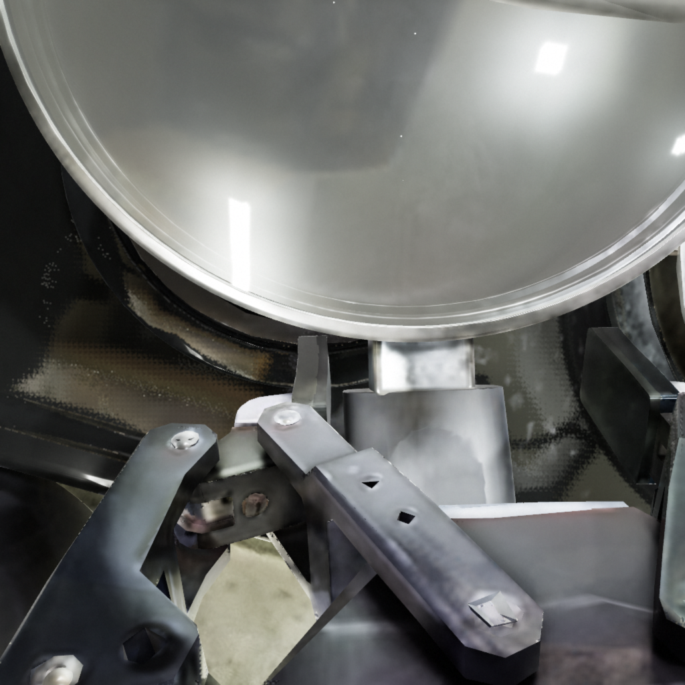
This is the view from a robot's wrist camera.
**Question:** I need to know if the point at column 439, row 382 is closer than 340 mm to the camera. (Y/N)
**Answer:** Y.

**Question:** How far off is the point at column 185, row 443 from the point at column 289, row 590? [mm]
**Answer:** It's about 202 mm.

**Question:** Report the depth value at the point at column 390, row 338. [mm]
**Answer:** It's 144 mm away.

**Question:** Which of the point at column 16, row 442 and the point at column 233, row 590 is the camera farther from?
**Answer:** the point at column 233, row 590

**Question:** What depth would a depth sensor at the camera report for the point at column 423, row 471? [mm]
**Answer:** The point at column 423, row 471 sits about 152 mm away.

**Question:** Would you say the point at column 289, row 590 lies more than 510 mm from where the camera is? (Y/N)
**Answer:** N.

